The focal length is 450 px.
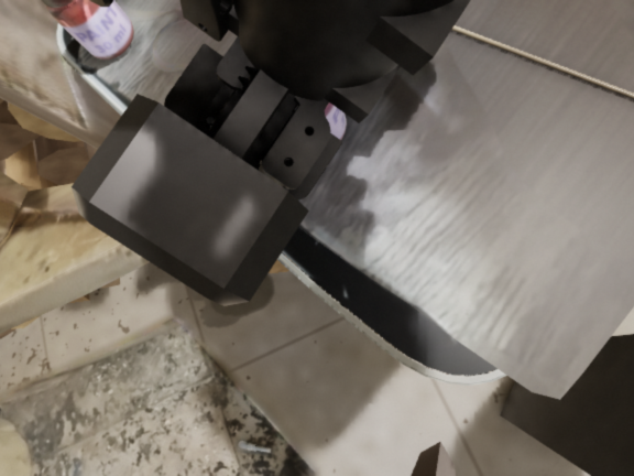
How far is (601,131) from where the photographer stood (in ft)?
0.737

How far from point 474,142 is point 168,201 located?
169 mm

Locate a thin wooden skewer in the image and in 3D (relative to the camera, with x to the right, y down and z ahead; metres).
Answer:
[608,85], at (0.140, -0.073, 0.227)

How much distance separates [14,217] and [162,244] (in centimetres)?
62.3

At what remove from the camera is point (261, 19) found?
107 millimetres

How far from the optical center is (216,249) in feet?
0.412

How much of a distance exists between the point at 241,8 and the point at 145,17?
0.230 meters

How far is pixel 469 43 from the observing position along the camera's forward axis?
9.83 inches

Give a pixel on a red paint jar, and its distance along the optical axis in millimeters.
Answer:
[78, 18], 260 millimeters

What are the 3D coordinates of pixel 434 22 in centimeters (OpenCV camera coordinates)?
(2.3, -4.2, 9.0)

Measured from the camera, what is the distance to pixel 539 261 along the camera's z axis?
215 millimetres

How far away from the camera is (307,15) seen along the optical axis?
0.305 ft

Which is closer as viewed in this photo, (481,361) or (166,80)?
(481,361)

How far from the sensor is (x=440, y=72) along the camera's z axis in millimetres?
249

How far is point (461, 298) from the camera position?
218mm

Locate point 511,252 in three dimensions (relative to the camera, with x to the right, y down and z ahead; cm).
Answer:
(9.1, 0.7, 21.9)

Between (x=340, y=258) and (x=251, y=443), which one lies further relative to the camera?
(x=251, y=443)

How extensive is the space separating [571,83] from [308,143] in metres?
0.164

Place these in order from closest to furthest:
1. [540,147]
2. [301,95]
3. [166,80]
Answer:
1. [301,95]
2. [540,147]
3. [166,80]
